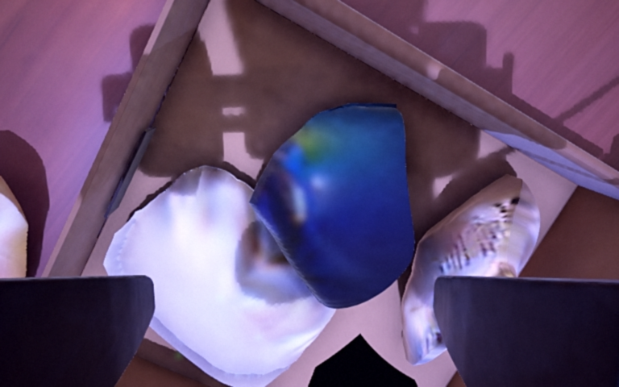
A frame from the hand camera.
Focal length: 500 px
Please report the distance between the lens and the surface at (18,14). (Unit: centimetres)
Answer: 20.8 centimetres
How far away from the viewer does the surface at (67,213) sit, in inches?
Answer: 9.0 inches
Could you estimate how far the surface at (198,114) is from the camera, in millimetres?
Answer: 219 millimetres
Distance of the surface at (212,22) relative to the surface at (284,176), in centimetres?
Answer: 7.6 centimetres
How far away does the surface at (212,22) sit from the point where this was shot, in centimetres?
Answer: 21.0 centimetres
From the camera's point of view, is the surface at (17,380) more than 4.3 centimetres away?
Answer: yes
